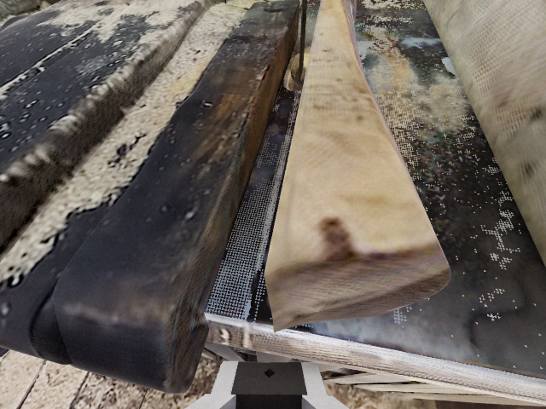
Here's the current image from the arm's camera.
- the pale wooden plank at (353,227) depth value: 9 cm
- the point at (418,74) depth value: 36 cm
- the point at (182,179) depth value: 19 cm
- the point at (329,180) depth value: 10 cm
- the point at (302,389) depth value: 6 cm
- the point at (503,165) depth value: 24 cm
